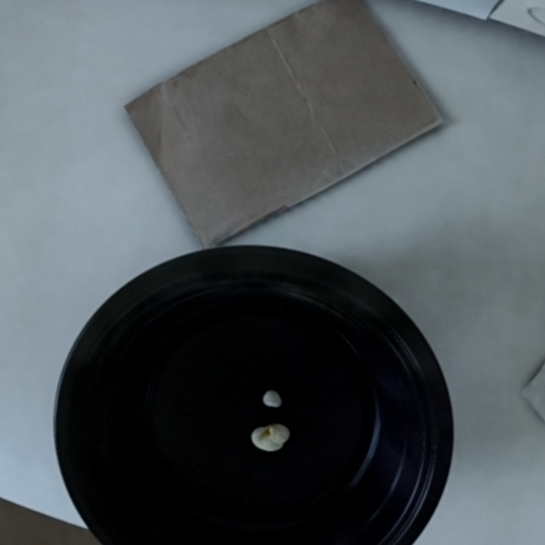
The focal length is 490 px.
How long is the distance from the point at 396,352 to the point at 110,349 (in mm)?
122

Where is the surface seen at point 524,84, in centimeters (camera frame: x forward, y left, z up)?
(28.1, -16.7, 12.8)

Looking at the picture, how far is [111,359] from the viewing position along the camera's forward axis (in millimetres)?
209

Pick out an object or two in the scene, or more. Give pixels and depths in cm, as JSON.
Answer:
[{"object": "black bowl", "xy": [232, 537], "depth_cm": 23.8}, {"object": "brown paper sheet", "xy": [266, 148], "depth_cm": 28.6}]

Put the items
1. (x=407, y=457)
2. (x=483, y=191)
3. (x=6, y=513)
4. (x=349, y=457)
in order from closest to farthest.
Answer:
(x=407, y=457) → (x=349, y=457) → (x=483, y=191) → (x=6, y=513)

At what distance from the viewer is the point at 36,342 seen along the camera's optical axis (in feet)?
0.977

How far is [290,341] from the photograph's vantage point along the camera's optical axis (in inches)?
9.49

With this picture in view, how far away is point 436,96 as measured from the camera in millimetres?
284

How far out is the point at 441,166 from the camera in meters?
0.286

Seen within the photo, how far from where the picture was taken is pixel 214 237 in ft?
0.943

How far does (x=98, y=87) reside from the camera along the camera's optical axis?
0.289 metres

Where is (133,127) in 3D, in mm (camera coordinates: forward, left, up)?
(289, 87, 91)

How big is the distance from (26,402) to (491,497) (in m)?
0.333

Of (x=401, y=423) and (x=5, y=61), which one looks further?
(x=5, y=61)

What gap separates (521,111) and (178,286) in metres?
0.246

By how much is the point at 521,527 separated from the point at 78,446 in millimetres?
310

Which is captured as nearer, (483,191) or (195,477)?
(195,477)

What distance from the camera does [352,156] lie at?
0.931 feet
